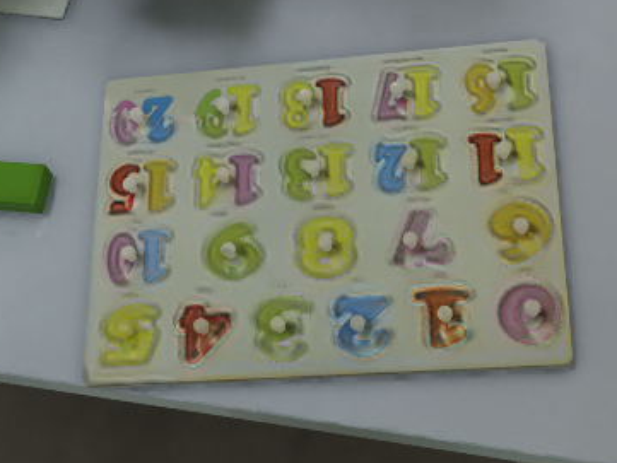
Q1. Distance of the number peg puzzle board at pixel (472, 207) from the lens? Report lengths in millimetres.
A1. 788

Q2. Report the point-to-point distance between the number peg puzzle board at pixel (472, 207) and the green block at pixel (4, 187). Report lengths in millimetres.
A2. 301

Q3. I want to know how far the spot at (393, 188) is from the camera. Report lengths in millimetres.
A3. 802

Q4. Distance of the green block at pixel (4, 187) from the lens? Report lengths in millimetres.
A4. 842

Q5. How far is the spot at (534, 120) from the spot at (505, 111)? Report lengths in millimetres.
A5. 19

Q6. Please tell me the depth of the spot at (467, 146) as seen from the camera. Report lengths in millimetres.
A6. 805

